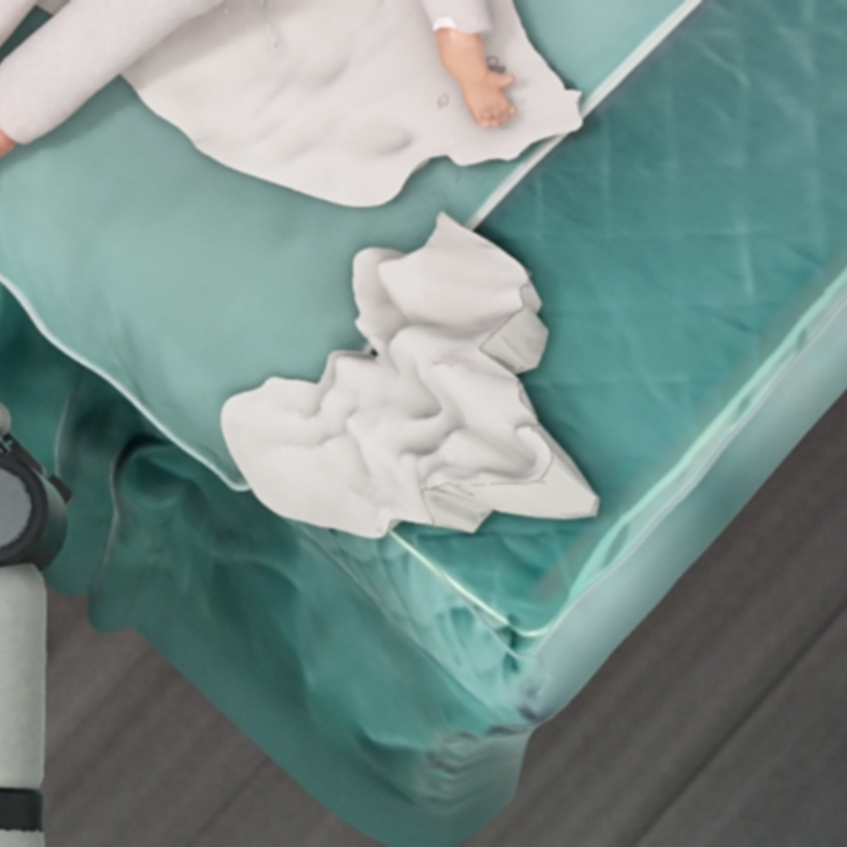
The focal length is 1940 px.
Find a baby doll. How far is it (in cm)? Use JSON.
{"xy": [23, 106], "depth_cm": 128.6}
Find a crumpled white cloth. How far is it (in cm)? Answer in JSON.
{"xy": [385, 441], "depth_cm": 125.5}
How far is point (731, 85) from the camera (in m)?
1.30
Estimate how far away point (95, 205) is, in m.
1.32
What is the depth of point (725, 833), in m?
1.86
